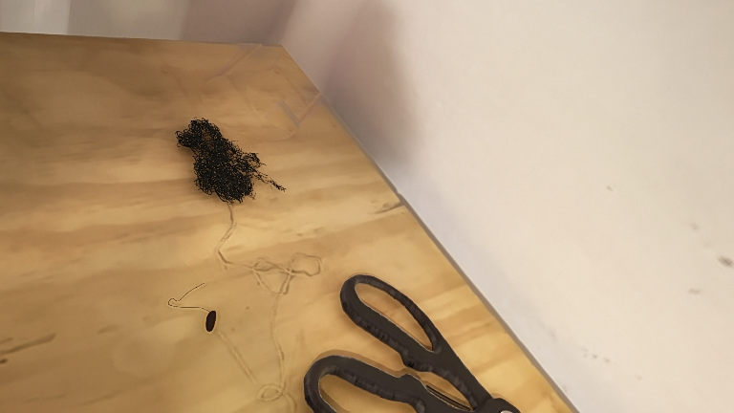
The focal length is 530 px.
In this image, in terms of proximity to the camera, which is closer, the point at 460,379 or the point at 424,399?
the point at 424,399

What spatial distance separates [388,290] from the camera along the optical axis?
332mm

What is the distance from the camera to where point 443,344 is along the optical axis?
317 mm

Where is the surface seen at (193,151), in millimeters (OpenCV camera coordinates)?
(-111, -35, 342)

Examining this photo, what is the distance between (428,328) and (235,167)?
0.159 m

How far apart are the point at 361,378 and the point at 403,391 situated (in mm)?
24

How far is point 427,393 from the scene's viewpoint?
11.31 inches

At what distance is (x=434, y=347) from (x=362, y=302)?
5.1 cm

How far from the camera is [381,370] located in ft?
0.937

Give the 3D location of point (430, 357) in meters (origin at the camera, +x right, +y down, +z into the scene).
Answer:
(0.036, 0.086, 0.305)

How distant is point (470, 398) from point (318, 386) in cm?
9.3

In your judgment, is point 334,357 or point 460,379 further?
point 460,379

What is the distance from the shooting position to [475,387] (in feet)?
1.004

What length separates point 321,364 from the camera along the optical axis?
270 millimetres

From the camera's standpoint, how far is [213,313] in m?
0.270

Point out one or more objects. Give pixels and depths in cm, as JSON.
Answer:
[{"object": "black handled scissors", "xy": [372, 381], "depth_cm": 27.7}]

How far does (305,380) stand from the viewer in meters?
0.263

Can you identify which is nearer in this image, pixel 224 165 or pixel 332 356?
pixel 332 356
